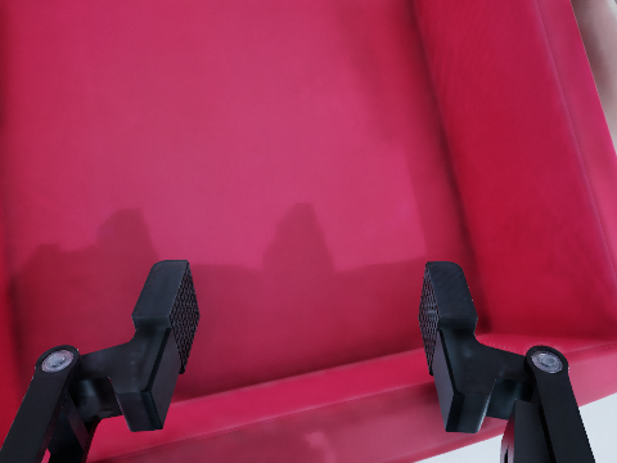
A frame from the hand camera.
<question>distance camera the surface at (351, 400)
Options: 206mm | 107mm</question>
<answer>107mm</answer>
<question>From this vantage point, how far off is the surface at (120, 441)?
Options: 115mm | 238mm</question>
<answer>115mm</answer>
<question>please estimate depth for the surface at (472, 260)
Options: 184mm | 301mm</question>
<answer>184mm</answer>
<question>Which is closer to where the photo was taken from, the surface at (265, 250) or the surface at (534, 416)?
Options: the surface at (265, 250) | the surface at (534, 416)</question>
<answer>the surface at (534, 416)</answer>
